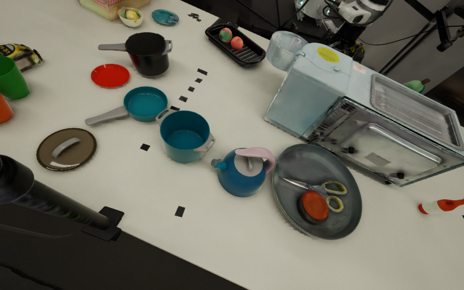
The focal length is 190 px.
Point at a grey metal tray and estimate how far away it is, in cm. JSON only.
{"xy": [416, 117], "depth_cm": 47.3}
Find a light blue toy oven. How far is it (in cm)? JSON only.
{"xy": [325, 89], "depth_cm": 45.0}
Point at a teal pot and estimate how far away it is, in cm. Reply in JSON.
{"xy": [191, 141], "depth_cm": 52.5}
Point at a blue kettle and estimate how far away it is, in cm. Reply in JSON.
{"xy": [241, 188], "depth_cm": 44.3}
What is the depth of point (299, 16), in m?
0.991
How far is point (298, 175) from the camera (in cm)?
54.4
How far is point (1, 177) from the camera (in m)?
0.136
